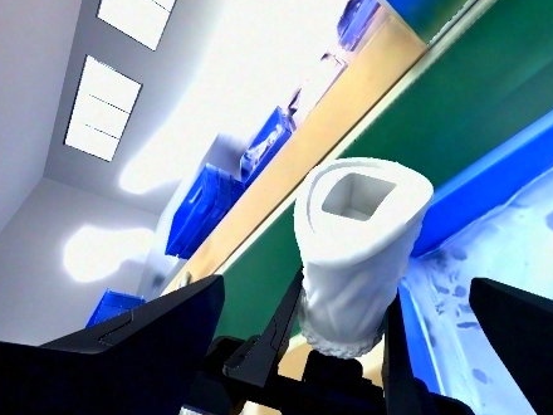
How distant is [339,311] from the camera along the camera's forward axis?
16.2 cm

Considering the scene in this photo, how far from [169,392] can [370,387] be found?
22.2cm

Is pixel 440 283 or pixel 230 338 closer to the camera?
pixel 230 338

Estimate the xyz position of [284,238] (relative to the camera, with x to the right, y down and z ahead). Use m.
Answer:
(0.034, 0.093, 0.896)

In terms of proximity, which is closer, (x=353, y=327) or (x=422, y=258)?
(x=353, y=327)

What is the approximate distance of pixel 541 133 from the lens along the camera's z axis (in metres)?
0.287

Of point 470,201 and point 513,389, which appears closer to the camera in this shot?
point 513,389

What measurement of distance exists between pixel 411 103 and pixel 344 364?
0.580 meters

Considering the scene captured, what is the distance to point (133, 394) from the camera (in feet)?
0.213

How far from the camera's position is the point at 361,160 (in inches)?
5.98

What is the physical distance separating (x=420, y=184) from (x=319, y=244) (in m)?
0.052

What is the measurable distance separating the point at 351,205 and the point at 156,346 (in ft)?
0.391

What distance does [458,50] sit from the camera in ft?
1.874

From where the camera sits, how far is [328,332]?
186mm

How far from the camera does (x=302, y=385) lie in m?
0.198

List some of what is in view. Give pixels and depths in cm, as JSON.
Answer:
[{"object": "blue tray", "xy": [485, 184], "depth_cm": 33.9}]

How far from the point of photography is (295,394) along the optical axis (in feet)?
0.637

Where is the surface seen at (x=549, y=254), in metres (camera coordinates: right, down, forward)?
(0.314, 0.054, 0.310)
